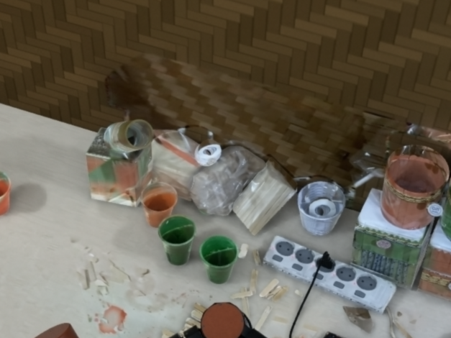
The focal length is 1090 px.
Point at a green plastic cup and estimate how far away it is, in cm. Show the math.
Pixel: (219, 252)
Edge pixels: (204, 264), (238, 252)
Size in pixels = sqrt((238 - 204)^2 + (264 - 252)^2) = 36 px
Real size: about 6.7 cm
Distance = focal length * real size / size in pixels = 1090 * 6.7 / 36 = 202.9 cm
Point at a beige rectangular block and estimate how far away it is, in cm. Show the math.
Pixel: (266, 203)
Edge pixels: (240, 219), (286, 172)
Size in pixels = sqrt((286 - 240)^2 + (219 - 172)^2) = 66 px
Real size: about 12.7 cm
Distance = focal length * real size / size in pixels = 1090 * 12.7 / 66 = 209.7 cm
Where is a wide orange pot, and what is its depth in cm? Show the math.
Pixel: (418, 199)
Edge pixels: (408, 229), (421, 145)
Size in pixels = sqrt((421 - 408)^2 + (229 - 145)^2) = 85 px
Real size: about 15.1 cm
Distance = focal length * real size / size in pixels = 1090 * 15.1 / 85 = 193.6 cm
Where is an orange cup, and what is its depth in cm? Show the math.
Pixel: (156, 211)
Edge pixels: (145, 213), (172, 186)
Size in pixels = sqrt((172 - 145)^2 + (213 - 186)^2) = 38 px
Real size: about 7.4 cm
Distance = focal length * real size / size in pixels = 1090 * 7.4 / 38 = 212.3 cm
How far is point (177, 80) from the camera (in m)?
2.036
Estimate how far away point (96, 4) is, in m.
1.947
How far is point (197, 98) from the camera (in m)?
2.056
